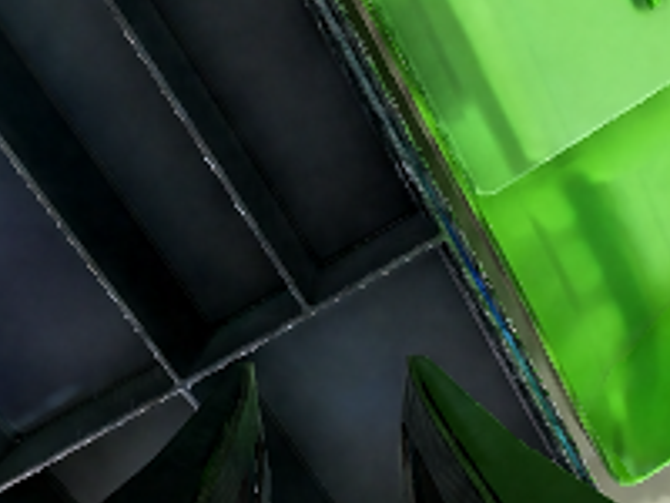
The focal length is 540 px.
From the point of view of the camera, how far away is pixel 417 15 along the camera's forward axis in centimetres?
18.6

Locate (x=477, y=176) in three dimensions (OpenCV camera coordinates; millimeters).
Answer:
(50, -25, 195)

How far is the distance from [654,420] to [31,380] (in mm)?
237

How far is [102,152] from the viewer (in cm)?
18.0

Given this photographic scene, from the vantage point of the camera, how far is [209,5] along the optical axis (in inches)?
6.71

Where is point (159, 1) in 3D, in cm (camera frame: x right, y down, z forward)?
(-5.4, -7.4, 17.0)

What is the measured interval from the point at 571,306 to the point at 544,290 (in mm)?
18

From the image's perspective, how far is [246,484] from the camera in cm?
8.8

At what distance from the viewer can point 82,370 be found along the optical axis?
0.646ft

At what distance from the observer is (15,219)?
7.27 inches

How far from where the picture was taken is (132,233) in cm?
17.9

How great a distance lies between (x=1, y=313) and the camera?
0.192 metres

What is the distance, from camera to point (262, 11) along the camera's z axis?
0.171 meters

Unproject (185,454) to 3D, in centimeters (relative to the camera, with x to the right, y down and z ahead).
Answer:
(-1.9, 2.5, 6.5)
